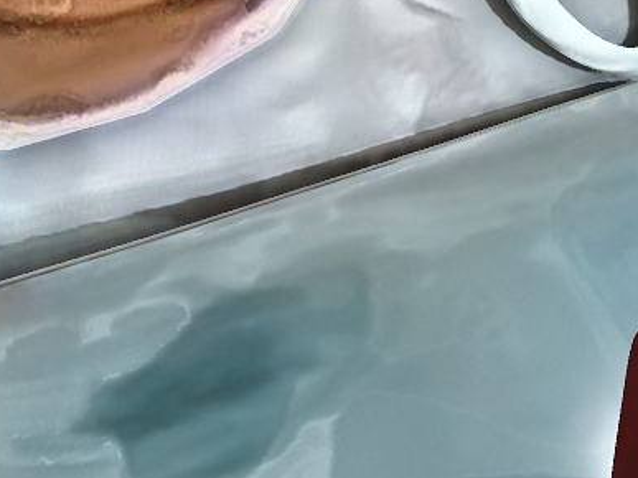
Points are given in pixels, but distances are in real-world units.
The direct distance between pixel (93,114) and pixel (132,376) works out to 0.07 m.
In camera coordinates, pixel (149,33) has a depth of 0.28 m.
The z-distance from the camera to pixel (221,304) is 0.26 m.
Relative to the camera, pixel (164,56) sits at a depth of 0.28 m.
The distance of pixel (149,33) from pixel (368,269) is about 0.08 m.
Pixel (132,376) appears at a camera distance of 0.25 m.
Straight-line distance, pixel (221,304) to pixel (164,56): 0.06 m.
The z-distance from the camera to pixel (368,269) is 0.27 m.
